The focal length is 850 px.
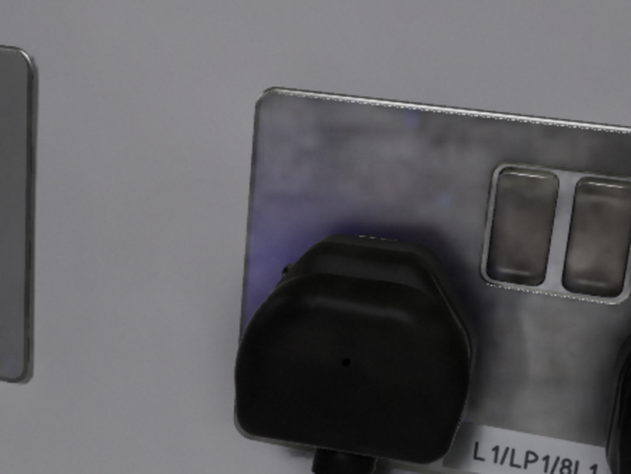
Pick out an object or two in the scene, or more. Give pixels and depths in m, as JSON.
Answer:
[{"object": "black plug", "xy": [377, 321], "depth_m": 0.175}]

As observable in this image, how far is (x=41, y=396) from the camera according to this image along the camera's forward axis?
0.235m

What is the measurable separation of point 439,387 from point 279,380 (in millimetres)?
35

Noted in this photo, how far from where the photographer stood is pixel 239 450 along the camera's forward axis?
0.719 feet

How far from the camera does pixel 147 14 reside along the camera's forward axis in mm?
207

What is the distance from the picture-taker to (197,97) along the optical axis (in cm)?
20.7

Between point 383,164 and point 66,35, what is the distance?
84 millimetres

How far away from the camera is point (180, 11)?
0.670 ft

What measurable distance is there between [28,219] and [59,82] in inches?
1.40

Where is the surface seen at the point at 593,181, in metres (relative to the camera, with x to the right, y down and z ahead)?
(0.059, -0.012, 0.176)

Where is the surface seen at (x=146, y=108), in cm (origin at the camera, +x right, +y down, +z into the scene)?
(-4.0, -3.1, 21.1)

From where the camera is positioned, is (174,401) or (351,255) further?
(174,401)

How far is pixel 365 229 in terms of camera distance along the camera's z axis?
197 mm

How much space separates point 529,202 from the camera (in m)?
0.182

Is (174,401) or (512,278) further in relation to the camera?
(174,401)

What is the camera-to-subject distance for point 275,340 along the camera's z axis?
0.600 feet

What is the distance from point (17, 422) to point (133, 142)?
0.281 feet
